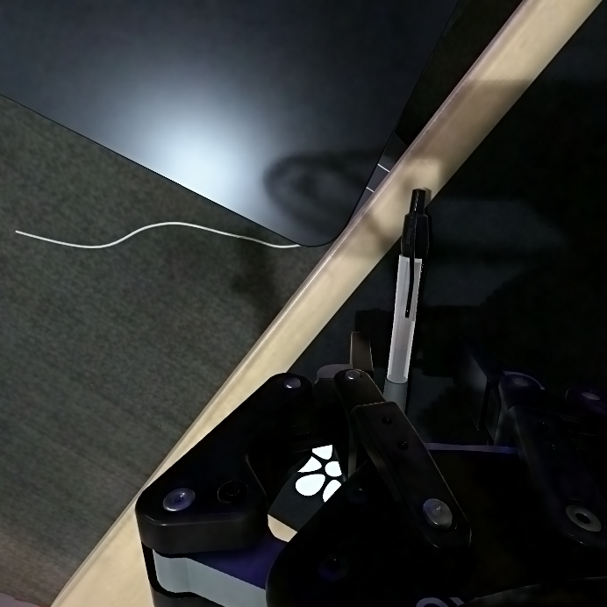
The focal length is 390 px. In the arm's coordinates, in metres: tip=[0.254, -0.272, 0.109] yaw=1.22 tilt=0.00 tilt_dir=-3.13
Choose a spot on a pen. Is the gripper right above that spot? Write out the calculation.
Pen: at (399, 360)
Going straight down, the gripper lands at: (406, 345)
Gap right in the picture ≈ -0.003 m
Gap up in the picture ≈ -0.007 m
Picture right, in the arm's axes = (cos(yaw), sin(yaw)) = (cos(1.22), sin(1.22)) = (0.344, 0.939)
Picture up, in the arm's axes = (-sin(yaw), cos(yaw)) = (-0.939, 0.344)
Move = gap right × picture right + gap up × picture up = -0.003 × (0.344, 0.939) + (-0.007) × (-0.939, 0.344) = (0.006, -0.005) m
Target = tip + move = (0.254, -0.272) + (0.006, -0.005) = (0.260, -0.277) m
Distance to move = √(0.006² + (-0.005)²) = 0.008 m
Lined up (within 0.02 m)? 0.008 < 0.02, so yes
